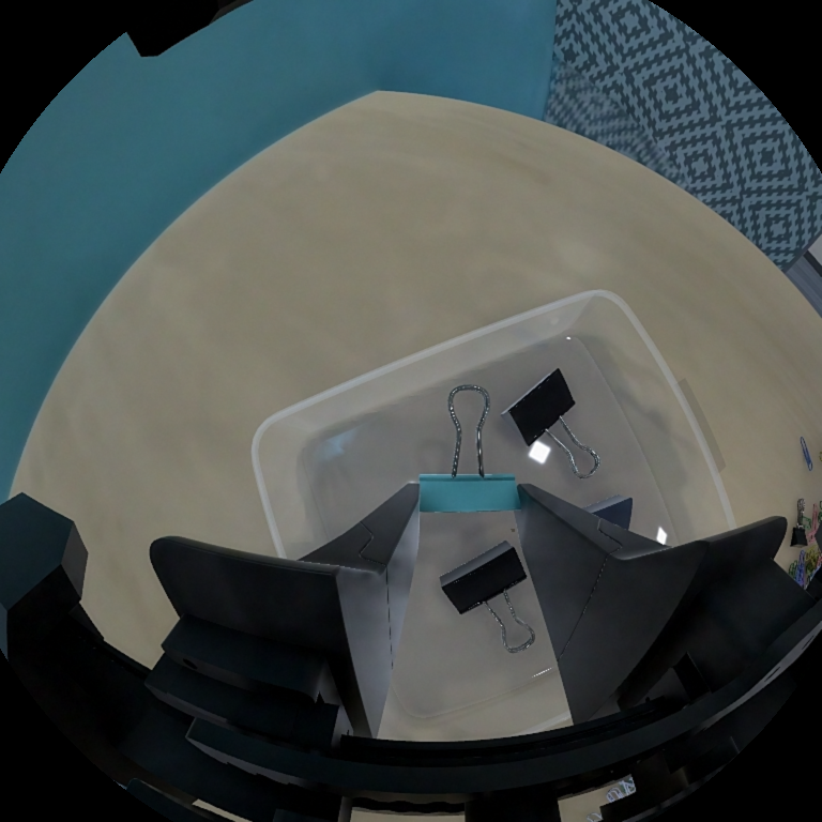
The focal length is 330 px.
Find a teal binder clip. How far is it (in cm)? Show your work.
Position in the image: (437, 491)
Edges: (465, 385), (470, 511)
Size in the image = √((470 - 465)² + (511 - 385)²) = 126 px
Actual size ≈ 4.0 cm
Depth = focal length × actual size / size in the image = 330 × 4.0 / 126 = 10.5 cm
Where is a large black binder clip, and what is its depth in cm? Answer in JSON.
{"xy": [532, 416], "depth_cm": 13.4}
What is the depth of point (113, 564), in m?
0.14
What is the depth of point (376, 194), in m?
0.21
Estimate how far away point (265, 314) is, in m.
0.18
